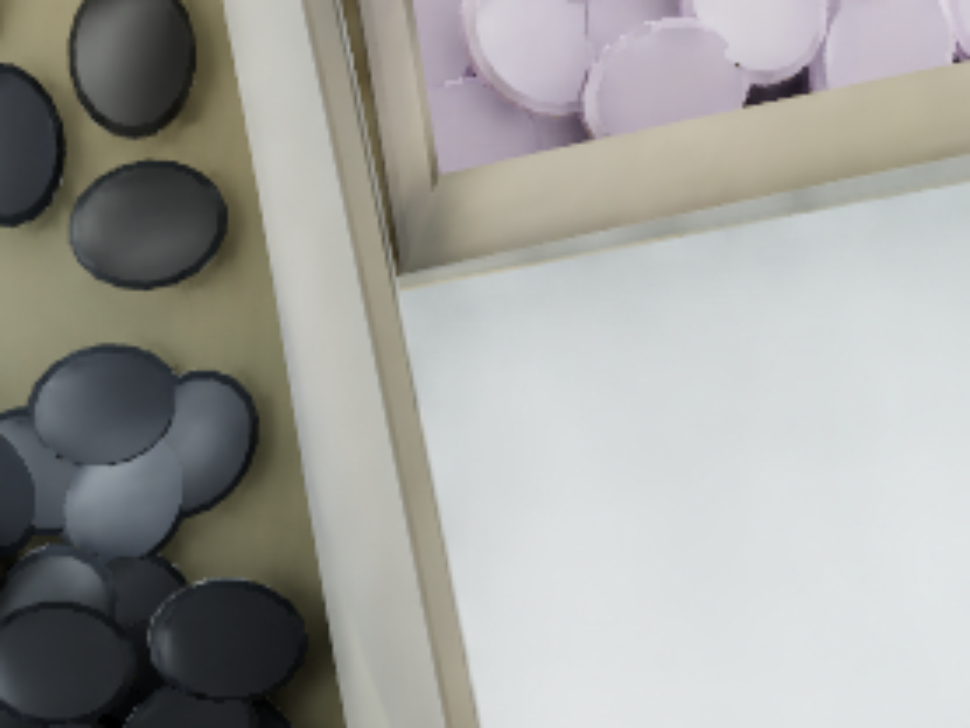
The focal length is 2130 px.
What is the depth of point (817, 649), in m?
0.177
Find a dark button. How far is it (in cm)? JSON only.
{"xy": [166, 204], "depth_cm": 16.8}
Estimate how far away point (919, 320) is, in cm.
17.4
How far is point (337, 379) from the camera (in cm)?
12.7
